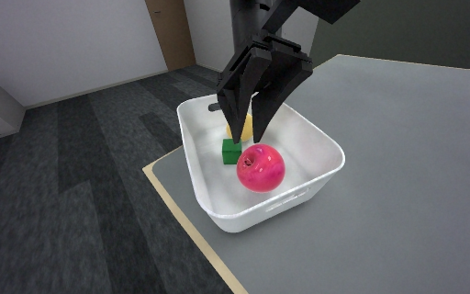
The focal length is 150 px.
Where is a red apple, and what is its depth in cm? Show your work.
Pixel: (255, 161)
Edges: (243, 151), (278, 186)
Span in pixels = √((278 − 243)² + (186 − 151)²) = 49 px
Physical span ≈ 7.8 cm
Depth = focal length × physical span / span in pixels = 150 × 7.8 / 49 = 23.9 cm
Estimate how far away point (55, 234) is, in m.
0.965
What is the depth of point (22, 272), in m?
0.829
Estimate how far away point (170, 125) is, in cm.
182.0
